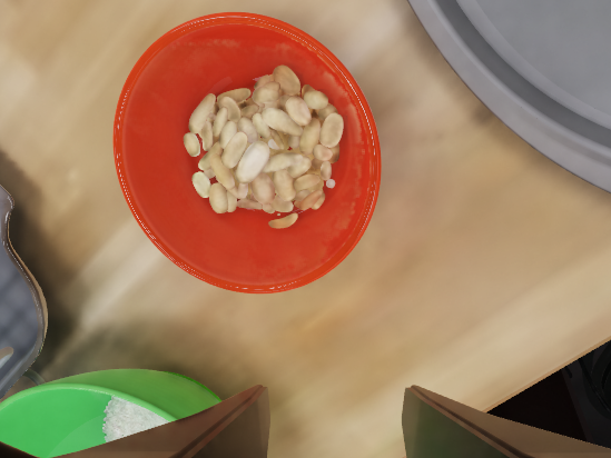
Euclidean the spot at pixel (42,424)–the peanut at (206,106)	20.4 centimetres
Euclidean the spot at pixel (204,86)–the spot at pixel (253,206)	6.0 centimetres
Euclidean the spot at pixel (592,103)–the spot at pixel (591,36)	2.7 centimetres
Euclidean the spot at pixel (189,93)–the spot at pixel (530,108)	14.7 centimetres
